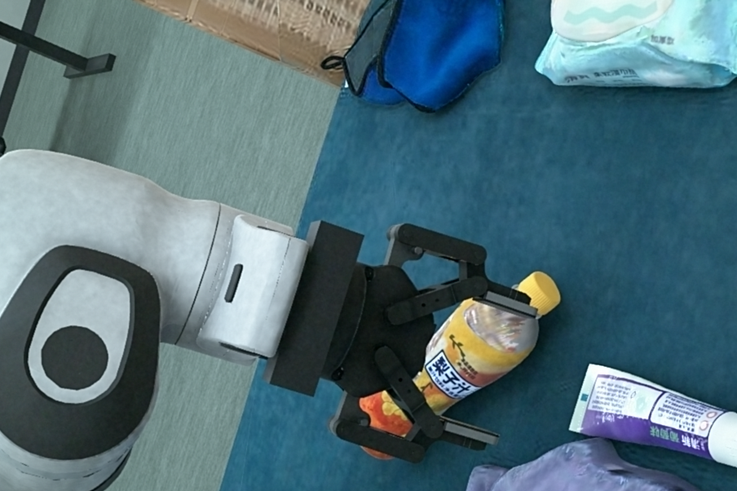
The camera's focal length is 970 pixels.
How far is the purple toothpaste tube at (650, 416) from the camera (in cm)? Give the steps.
Actual size: about 4.0 cm
Edges: (643, 444), (659, 385)
Size in pixels = sqrt((659 - 643)^2 + (444 - 385)^2) = 61 px
Distance = focal length * actual size / size in pixels = 970 * 4.0 / 61 = 63.6 cm
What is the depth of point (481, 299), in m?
0.608
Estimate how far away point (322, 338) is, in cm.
51.1
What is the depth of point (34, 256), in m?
0.505
